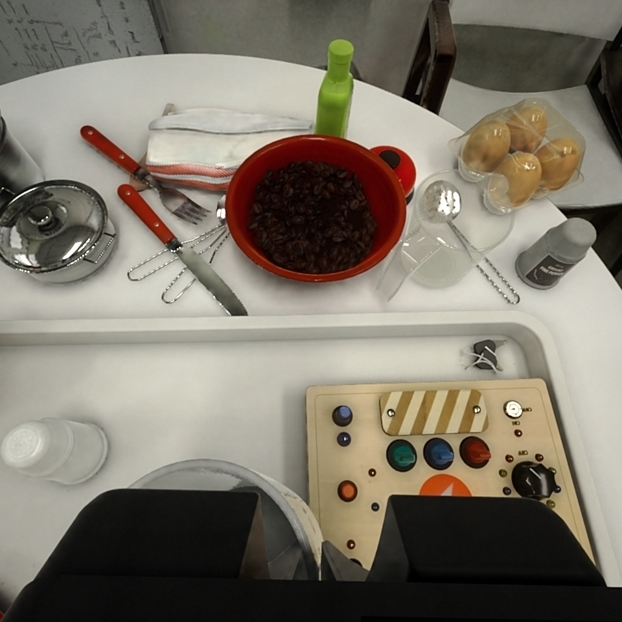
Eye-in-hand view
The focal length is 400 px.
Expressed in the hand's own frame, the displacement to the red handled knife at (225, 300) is 8.2cm to the left, 0.9cm up and 24.9cm forward.
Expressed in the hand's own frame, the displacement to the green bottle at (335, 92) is 1.9cm to the right, 19.1cm up and 31.8cm forward.
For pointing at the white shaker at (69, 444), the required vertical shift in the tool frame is down.
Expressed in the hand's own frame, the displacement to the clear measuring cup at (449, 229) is 13.5cm to the right, 6.7cm up and 30.3cm forward.
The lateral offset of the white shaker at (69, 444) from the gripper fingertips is 16.4cm to the left.
